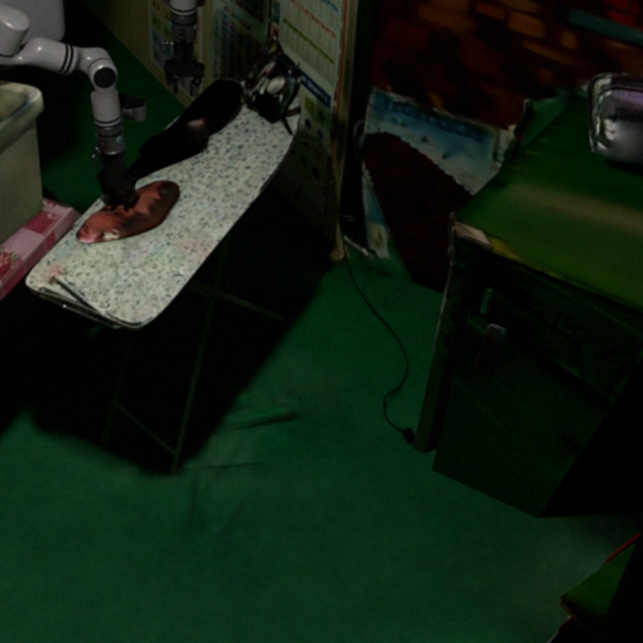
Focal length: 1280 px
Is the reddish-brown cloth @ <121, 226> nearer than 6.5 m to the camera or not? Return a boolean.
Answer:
true
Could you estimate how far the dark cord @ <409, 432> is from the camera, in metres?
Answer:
3.33 m
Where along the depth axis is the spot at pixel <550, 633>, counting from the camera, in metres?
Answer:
2.99 m
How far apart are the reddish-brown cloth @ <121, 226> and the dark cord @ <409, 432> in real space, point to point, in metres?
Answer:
0.99 m
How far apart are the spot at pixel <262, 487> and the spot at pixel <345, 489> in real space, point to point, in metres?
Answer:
0.21 m
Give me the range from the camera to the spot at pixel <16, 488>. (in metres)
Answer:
3.14 m
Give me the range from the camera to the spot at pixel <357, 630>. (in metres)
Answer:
2.95 m
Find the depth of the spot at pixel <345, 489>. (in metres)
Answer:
3.23 m
